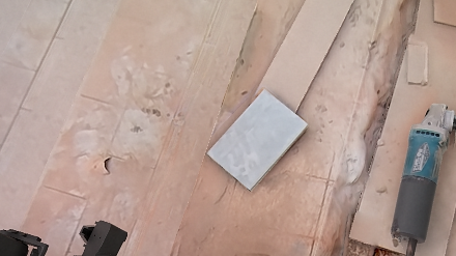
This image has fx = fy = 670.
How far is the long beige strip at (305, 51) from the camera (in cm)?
123.3
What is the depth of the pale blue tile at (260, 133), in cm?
119.4
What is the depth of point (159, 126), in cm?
135.8
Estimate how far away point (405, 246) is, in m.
1.135
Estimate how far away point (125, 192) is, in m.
1.303
